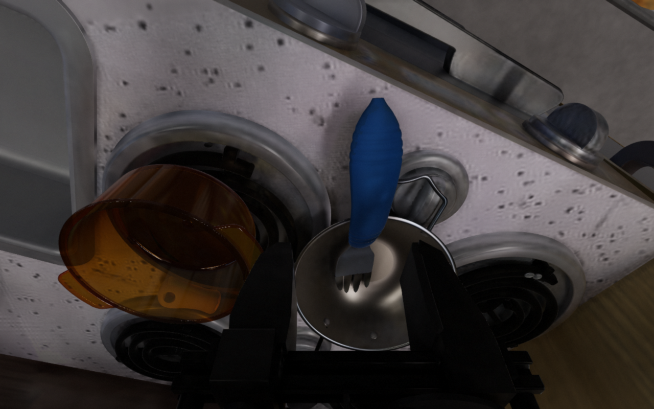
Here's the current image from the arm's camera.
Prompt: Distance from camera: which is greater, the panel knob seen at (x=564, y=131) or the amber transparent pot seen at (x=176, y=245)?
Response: Comparing the panel knob seen at (x=564, y=131) with the amber transparent pot seen at (x=176, y=245), the object at greater depth is the panel knob.

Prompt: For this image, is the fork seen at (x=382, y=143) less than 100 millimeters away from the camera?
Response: Nope.

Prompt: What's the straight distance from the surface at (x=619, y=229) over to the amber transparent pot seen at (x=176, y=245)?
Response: Measured in 3D, the distance from the surface at (x=619, y=229) to the amber transparent pot seen at (x=176, y=245) is 277 millimeters.

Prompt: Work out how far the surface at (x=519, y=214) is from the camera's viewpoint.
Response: Seen from the camera, the surface at (x=519, y=214) lies at a depth of 204 millimeters.

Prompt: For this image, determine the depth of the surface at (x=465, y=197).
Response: From the lens, the surface at (x=465, y=197) is about 192 millimeters away.

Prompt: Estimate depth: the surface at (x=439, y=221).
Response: Looking through the camera, the surface at (x=439, y=221) is about 202 millimeters away.

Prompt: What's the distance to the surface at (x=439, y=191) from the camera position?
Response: Along the camera's viewing axis, the surface at (x=439, y=191) is 168 millimeters out.

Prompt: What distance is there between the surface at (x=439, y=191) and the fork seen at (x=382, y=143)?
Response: In the real scene, the surface at (x=439, y=191) and the fork seen at (x=382, y=143) are separated by 49 millimeters, point to point.

